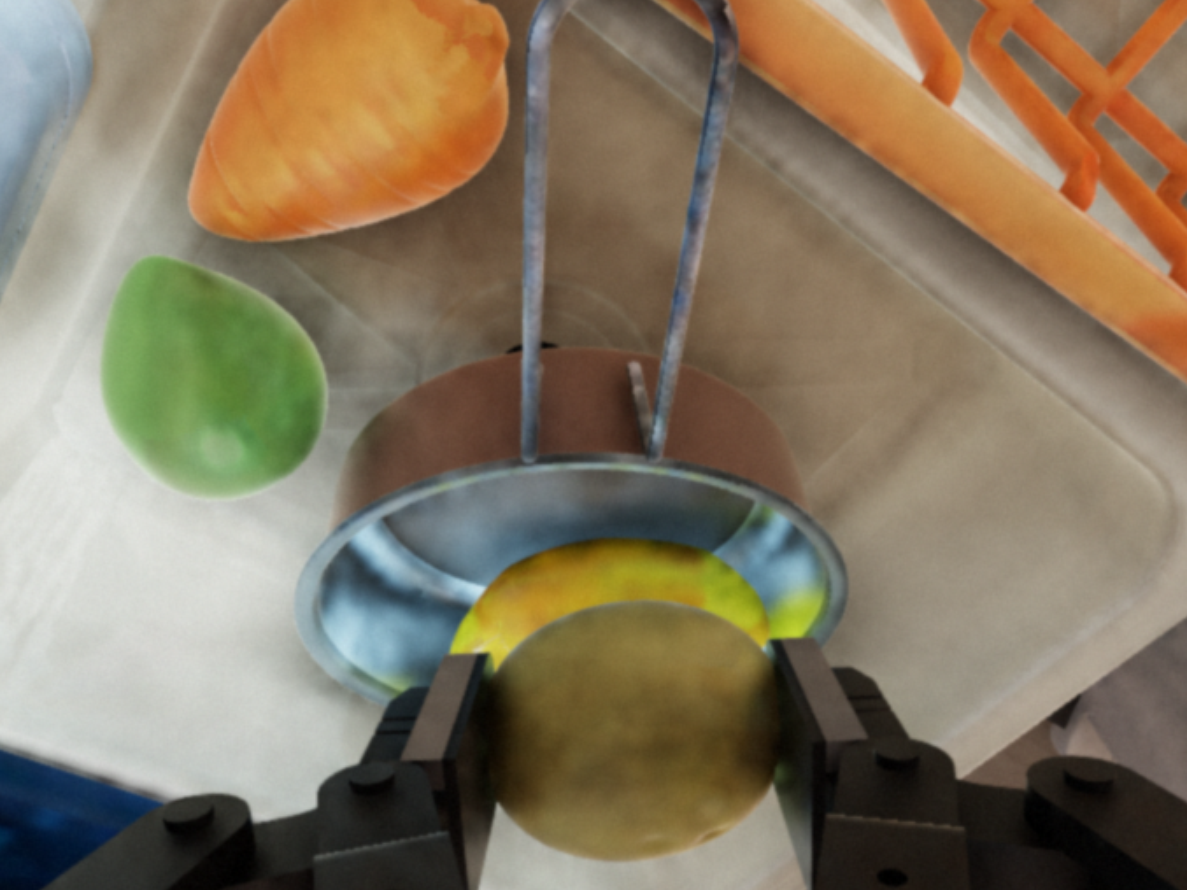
Query: Say how far the green lime near <248, 374> is from the orange carrot near <291, 127>. Measure in cm. A rough figure will do.
Result: 4 centimetres
Query: Is the metal pan nearer the camera than the orange drying rack, or is it the reverse?
Result: the orange drying rack
Query: How wide must the gripper open to fit around the yellow potato, in cm? A rough figure will do.
Result: 4 centimetres
Query: closer to camera: the green lime or the yellow potato?
Result: the yellow potato
Query: How far is the yellow potato near <647, 754> from the metal pan near <411, 496>, in cm? A rough figure will do.
Result: 5 centimetres
